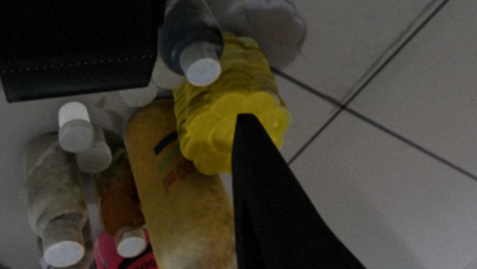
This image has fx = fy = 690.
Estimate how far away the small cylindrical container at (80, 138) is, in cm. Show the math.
Real size: about 4.2 cm
Opposite edges: (75, 102), (77, 152)
Apparent size = sqrt((77 - 75)^2 + (152 - 102)^2) = 50 px
Distance from the camera = focal length * real size / apparent size = 690 * 4.2 / 50 = 58.0 cm
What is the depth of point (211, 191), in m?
0.51
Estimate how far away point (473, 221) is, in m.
0.80
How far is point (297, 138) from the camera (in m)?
0.66
